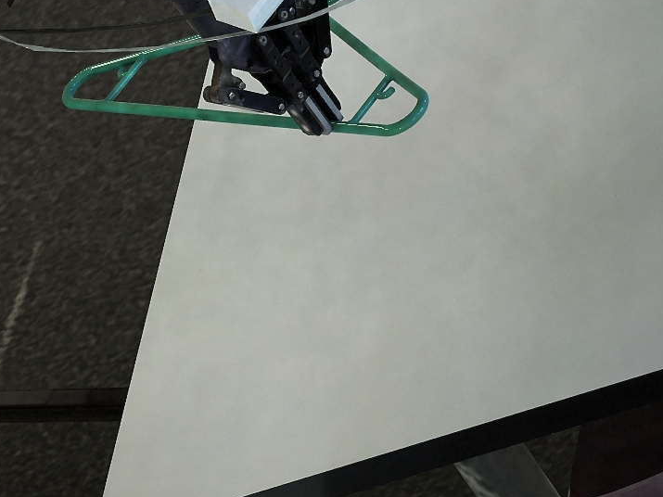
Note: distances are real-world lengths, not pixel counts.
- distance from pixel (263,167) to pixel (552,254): 1 ft
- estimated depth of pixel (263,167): 10 ft
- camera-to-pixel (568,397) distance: 8 ft
